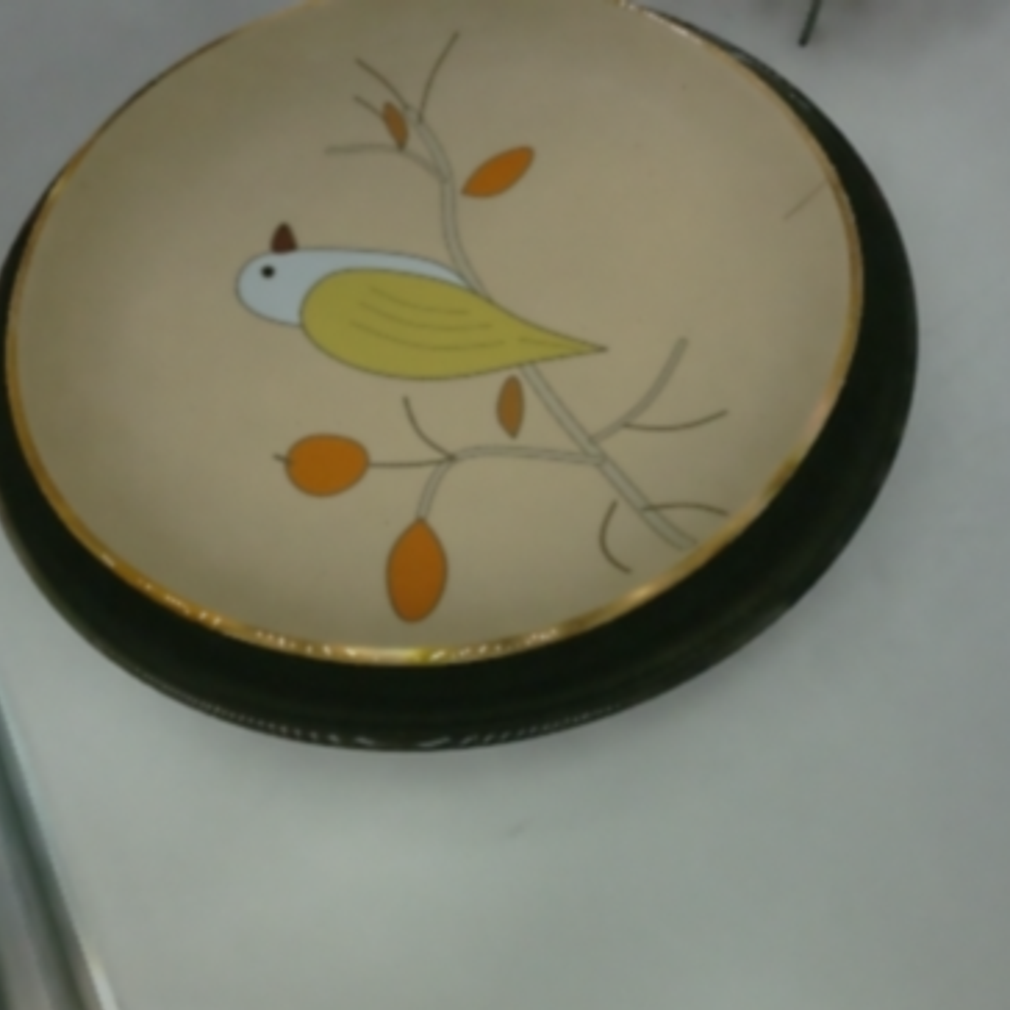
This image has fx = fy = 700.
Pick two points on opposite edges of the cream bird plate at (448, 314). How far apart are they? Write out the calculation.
Physical size ≈ 19.8 cm
Edges: (9, 332), (857, 332)
Size in pixels = 857 - 9 = 848 px
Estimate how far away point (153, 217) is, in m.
0.195
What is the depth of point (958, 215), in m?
0.208
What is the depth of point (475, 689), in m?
0.142
